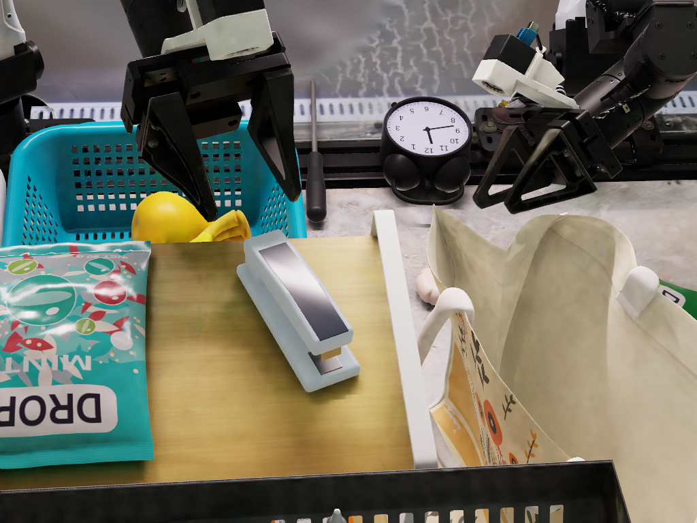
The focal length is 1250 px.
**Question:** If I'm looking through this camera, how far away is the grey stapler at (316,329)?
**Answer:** About 27.9 in

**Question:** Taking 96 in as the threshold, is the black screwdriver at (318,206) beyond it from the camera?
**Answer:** No

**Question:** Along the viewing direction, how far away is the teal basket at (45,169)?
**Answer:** About 47.4 in

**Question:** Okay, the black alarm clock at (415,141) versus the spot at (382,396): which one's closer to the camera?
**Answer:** The spot at (382,396)

